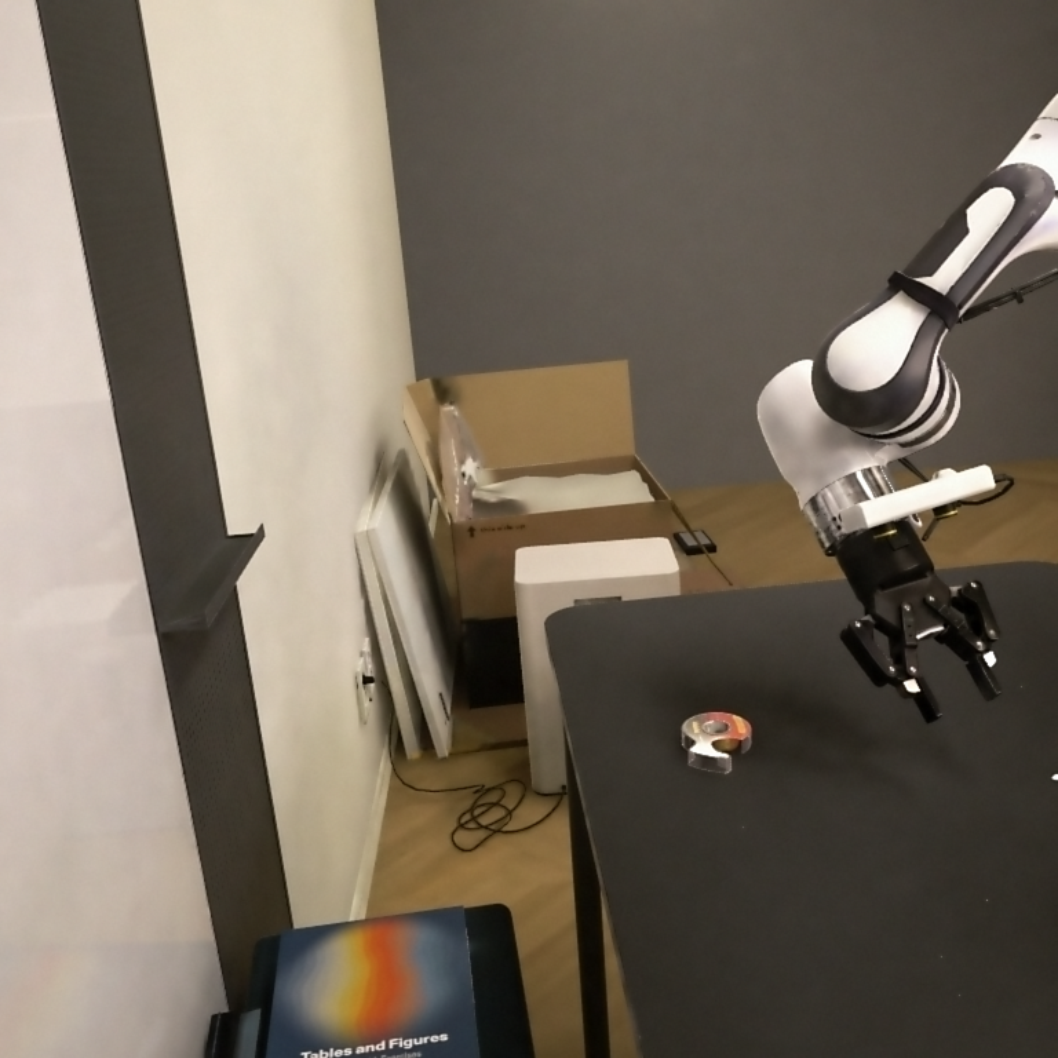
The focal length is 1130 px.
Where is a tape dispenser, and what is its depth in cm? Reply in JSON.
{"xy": [722, 736], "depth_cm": 109.0}
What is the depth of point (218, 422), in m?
1.427
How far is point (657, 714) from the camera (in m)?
1.178
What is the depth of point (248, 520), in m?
1.542
